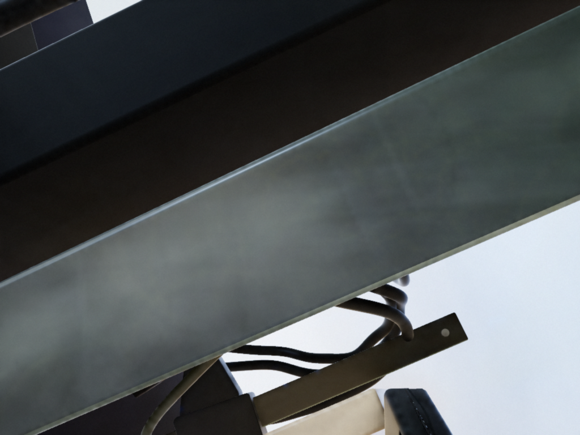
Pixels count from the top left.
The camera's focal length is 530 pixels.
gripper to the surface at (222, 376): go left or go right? Left
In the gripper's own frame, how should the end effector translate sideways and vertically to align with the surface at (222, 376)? Left by 7.2 centimetres; down by 4.3 centimetres
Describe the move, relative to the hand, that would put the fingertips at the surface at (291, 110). Left by 3.3 centimetres; up by 9.7 centimetres; forward by 5.3 centimetres
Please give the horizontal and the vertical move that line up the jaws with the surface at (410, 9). Right by 0.6 centimetres; up by 12.7 centimetres
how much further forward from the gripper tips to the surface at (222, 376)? About 14.3 centimetres
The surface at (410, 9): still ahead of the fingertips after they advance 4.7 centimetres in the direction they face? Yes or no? No
